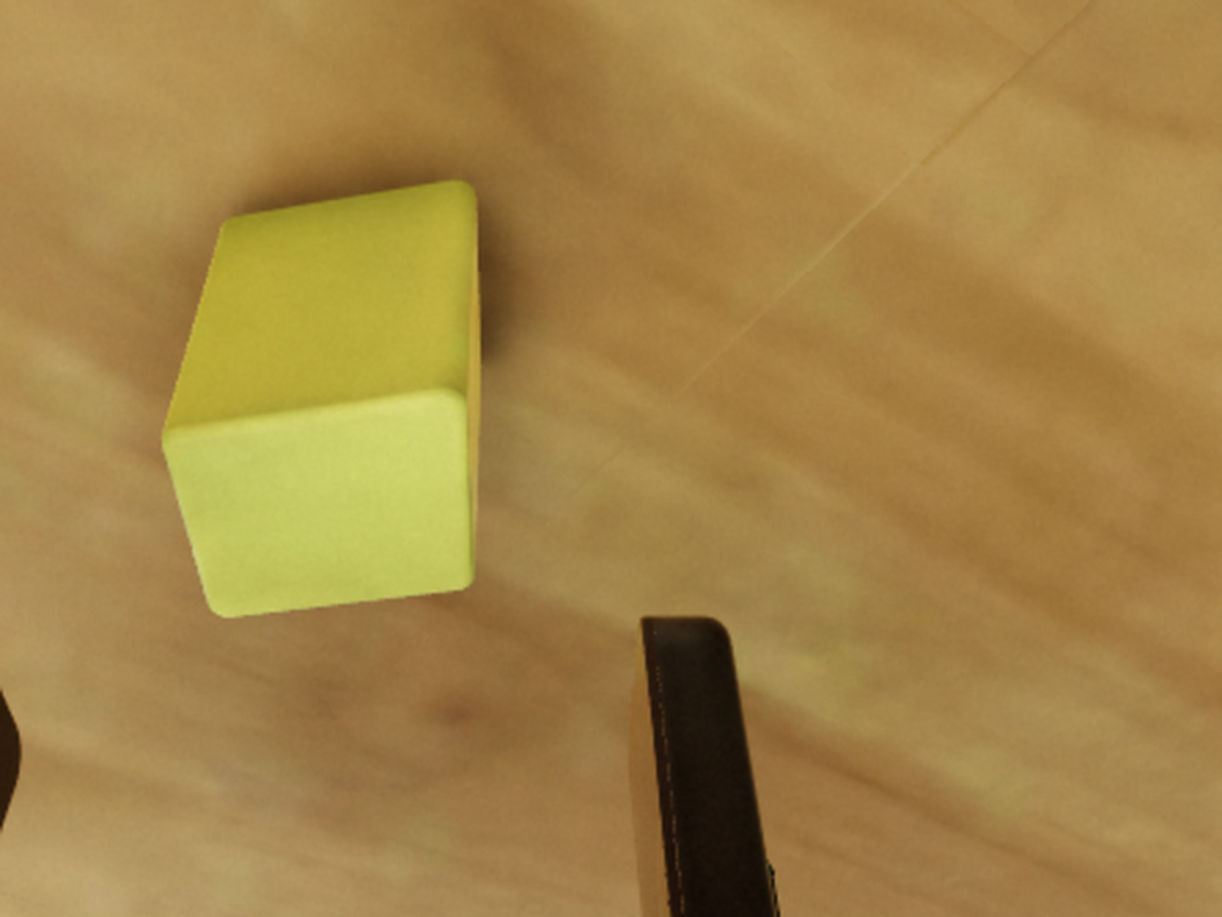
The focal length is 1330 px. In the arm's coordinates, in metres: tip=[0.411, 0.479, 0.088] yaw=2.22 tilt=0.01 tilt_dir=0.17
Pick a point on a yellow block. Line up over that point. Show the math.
Yellow block: pixel (317, 350)
Where the gripper would land: (338, 510)
Offset right in the image ≈ -0.002 m
Offset up in the image ≈ 0.014 m
Image right, in the arm's axes = (cos(yaw), sin(yaw)) = (cos(2.22), sin(2.22)) = (-0.605, 0.797)
Image up, in the arm's axes = (-sin(yaw), cos(yaw)) = (-0.797, -0.605)
Move = offset right · image right + offset up · image up = -0.002 · (-0.605, 0.797) + 0.014 · (-0.797, -0.605) = (-0.010, -0.010) m
New position = tip + move = (0.411, 0.479) + (-0.010, -0.010) = (0.401, 0.469) m
Distance to move = √((-0.010)² + (-0.010)²) = 0.014 m
Lined up before moving (within 0.02 m)? 0.014 < 0.02, so yes
